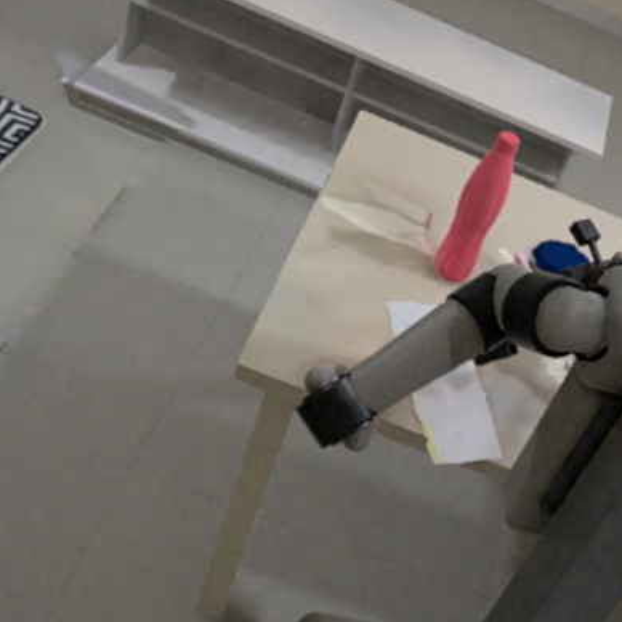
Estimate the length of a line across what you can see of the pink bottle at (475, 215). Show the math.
Real size ≈ 7.0 cm
Opposite edges: (456, 207), (493, 224)
Size in the image = √((493 − 456)² + (224 − 207)²) = 41 px
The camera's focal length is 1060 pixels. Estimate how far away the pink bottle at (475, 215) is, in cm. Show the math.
Depth = focal length × real size / size in the image = 1060 × 7.0 / 41 = 181.0 cm
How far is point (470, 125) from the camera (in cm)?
330.1
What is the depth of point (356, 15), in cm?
302.4
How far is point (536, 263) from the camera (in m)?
2.07
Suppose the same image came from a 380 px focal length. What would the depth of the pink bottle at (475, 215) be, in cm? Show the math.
Depth = focal length × real size / size in the image = 380 × 7.0 / 41 = 64.9 cm
